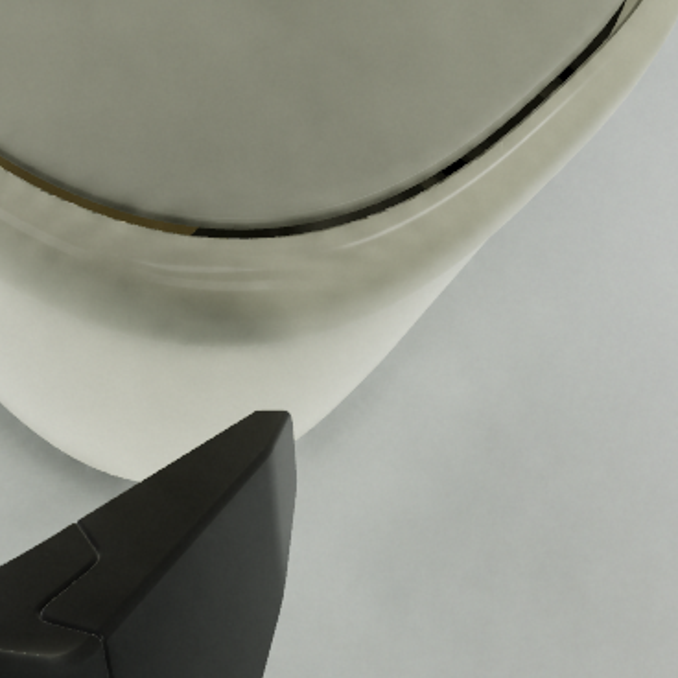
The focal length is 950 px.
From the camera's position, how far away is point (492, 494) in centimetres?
24.1

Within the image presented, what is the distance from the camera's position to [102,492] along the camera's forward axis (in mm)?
223

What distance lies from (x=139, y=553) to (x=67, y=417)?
113 millimetres

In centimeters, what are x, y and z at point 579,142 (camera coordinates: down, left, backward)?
(-2.6, -3.2, -12.6)

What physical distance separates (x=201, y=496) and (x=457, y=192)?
0.049 meters

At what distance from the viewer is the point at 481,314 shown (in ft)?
0.842

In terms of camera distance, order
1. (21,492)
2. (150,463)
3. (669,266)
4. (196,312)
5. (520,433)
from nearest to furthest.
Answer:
(196,312) < (150,463) < (21,492) < (520,433) < (669,266)

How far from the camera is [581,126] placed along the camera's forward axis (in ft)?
0.398

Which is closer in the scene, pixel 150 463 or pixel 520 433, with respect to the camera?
pixel 150 463

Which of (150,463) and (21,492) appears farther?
(21,492)

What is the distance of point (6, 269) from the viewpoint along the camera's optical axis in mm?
107

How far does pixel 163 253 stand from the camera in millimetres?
101

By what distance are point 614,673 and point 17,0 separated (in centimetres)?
20.2

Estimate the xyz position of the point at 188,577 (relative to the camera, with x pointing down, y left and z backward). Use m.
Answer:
(0.018, 0.012, -0.074)

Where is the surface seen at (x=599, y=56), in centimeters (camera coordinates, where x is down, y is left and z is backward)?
(-3.7, -3.4, -12.1)

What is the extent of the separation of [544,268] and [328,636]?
0.383 ft

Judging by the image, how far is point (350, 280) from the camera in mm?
108

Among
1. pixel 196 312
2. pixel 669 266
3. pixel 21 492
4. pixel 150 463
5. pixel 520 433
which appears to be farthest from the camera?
pixel 669 266

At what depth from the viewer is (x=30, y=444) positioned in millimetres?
223

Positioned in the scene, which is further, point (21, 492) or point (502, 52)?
point (21, 492)

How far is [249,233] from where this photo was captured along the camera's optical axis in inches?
4.64

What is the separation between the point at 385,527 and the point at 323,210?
140mm

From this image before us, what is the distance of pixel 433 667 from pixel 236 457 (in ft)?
0.498
